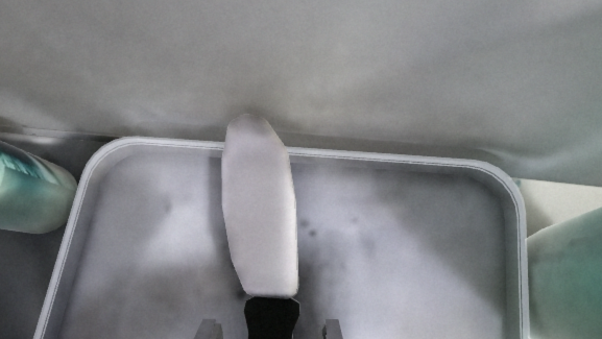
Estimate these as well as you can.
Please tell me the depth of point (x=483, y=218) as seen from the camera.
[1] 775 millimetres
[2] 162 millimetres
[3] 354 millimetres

[2]

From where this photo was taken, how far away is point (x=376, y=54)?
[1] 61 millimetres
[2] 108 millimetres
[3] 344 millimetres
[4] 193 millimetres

[2]

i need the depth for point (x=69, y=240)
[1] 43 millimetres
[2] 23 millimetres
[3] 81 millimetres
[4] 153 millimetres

[4]

